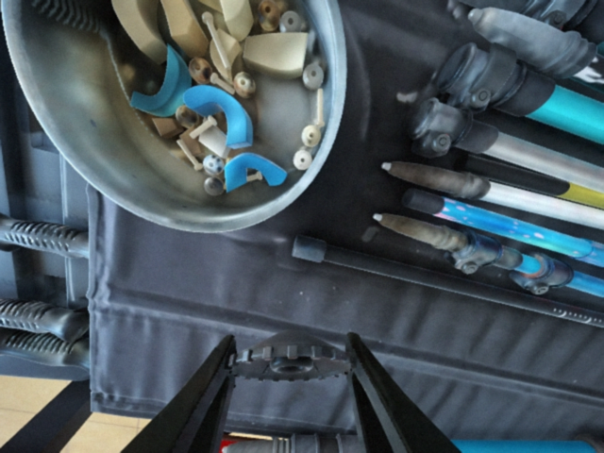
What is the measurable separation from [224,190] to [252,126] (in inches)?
1.93

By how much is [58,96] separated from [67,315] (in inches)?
9.92

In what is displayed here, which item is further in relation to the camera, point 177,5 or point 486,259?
point 486,259

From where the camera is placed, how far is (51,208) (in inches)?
9.12

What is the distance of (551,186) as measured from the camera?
0.143 meters

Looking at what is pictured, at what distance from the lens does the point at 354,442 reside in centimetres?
20.9

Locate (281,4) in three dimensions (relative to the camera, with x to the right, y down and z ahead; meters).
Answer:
(-0.012, -0.135, 0.117)

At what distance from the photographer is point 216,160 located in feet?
0.432

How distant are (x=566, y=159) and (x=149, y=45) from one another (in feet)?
0.877

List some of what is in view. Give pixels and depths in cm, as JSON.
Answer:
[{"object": "grey round pole basket", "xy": [274, 362], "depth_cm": 7.8}, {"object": "teal hiking pole", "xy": [472, 72], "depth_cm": 11.3}]

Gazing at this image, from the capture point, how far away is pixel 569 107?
0.394 ft

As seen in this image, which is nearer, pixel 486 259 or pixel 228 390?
pixel 228 390

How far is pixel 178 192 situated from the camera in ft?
0.457

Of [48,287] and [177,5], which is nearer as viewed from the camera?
[177,5]

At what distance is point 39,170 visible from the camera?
220 millimetres

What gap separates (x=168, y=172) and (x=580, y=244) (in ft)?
1.024

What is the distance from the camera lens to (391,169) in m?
0.135

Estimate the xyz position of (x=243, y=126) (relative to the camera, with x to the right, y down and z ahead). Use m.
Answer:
(-0.036, -0.060, 0.117)
